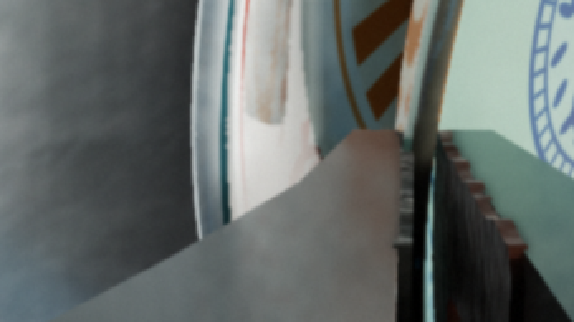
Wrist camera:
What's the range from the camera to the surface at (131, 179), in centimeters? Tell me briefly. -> The surface at (131, 179) lies at roughly 15.3 centimeters from the camera.
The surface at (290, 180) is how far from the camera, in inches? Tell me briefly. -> The depth of the surface at (290, 180) is 6.1 inches.
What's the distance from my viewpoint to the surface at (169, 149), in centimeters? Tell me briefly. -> The distance from the camera to the surface at (169, 149) is 15.5 centimeters.
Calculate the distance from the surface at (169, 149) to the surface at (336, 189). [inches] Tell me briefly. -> Measured in 3D, the distance from the surface at (169, 149) to the surface at (336, 189) is 2.1 inches.
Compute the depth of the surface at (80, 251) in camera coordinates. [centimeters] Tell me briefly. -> The depth of the surface at (80, 251) is 15.1 centimeters.
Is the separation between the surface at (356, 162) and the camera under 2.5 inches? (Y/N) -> N.
